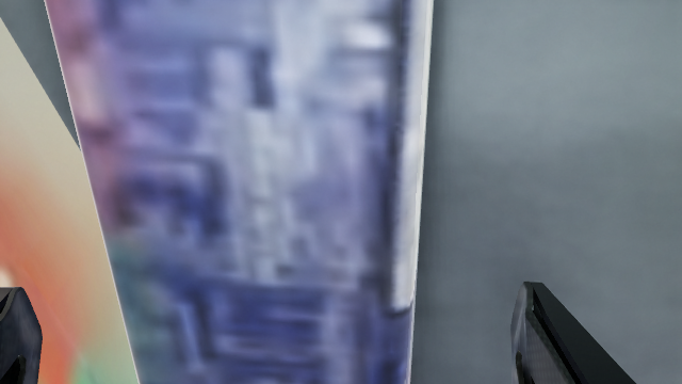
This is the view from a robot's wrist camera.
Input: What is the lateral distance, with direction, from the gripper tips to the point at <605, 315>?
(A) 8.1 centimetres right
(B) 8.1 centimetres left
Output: (A) 8.1 centimetres right
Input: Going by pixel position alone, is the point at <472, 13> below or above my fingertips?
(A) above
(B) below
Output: (A) above
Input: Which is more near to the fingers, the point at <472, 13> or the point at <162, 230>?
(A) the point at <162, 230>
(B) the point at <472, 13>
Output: (A) the point at <162, 230>
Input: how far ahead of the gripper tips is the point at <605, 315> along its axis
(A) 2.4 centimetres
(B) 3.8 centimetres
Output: (B) 3.8 centimetres
